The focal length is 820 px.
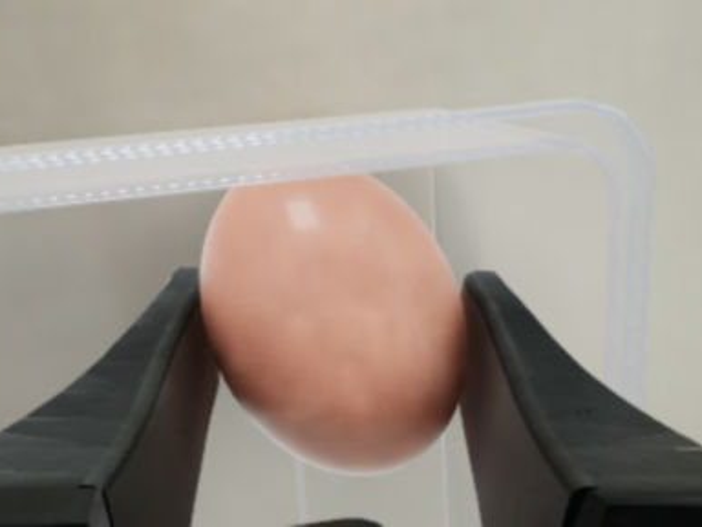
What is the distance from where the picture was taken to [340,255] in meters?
0.119

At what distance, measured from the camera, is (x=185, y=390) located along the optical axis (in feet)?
0.414

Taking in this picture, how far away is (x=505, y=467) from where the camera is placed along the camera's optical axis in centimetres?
11.4

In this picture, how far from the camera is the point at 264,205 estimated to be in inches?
4.79

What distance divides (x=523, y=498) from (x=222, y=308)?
5.2 cm

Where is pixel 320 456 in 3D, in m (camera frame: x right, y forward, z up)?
(-0.005, 0.131, -0.031)

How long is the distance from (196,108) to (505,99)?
0.062m

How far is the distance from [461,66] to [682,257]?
0.225 feet

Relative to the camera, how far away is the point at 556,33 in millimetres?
166

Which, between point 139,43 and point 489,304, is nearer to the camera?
point 489,304

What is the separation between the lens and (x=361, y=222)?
0.121 m

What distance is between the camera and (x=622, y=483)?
0.278ft

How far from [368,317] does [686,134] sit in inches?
3.85

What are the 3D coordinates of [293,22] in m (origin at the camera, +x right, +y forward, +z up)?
(-0.011, 0.156, 0.046)

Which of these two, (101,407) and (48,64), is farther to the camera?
(48,64)

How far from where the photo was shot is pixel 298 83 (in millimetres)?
159

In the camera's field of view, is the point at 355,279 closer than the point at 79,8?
Yes
